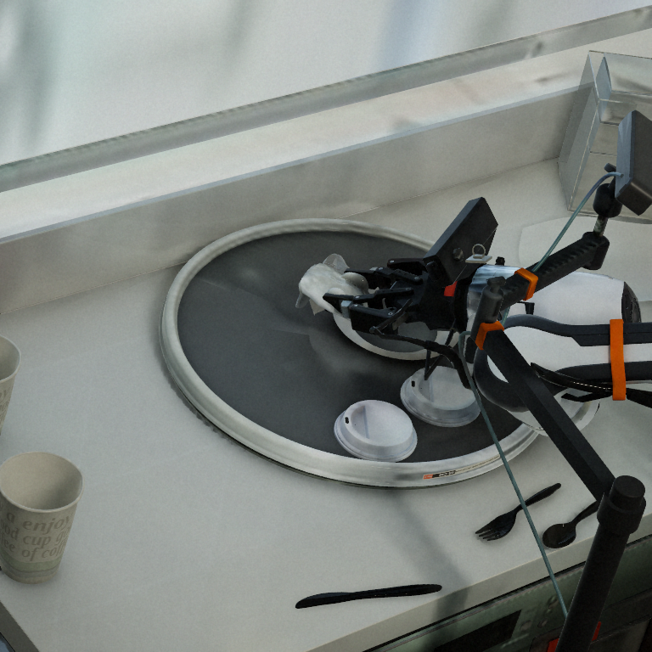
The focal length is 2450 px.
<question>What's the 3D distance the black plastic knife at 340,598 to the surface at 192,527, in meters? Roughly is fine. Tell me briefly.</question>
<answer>I'd say 0.2 m.</answer>
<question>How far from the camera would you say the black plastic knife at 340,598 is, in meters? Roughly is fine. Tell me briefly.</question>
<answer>Around 2.5 m.</answer>
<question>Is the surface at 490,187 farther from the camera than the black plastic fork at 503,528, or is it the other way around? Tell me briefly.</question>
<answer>The surface at 490,187, I'd say.</answer>
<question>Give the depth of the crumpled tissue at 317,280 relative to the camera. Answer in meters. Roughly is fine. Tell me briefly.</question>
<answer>Roughly 2.7 m.</answer>
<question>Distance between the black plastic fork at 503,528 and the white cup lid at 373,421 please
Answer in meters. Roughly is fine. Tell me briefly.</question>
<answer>Best guess: 0.2 m.</answer>
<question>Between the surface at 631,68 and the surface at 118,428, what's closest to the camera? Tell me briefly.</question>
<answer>That's the surface at 118,428.</answer>
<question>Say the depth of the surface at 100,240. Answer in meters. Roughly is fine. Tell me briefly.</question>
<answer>The surface at 100,240 sits about 2.8 m away.</answer>
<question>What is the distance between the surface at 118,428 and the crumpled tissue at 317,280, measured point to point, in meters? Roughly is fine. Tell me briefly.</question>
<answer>Best guess: 0.3 m.</answer>
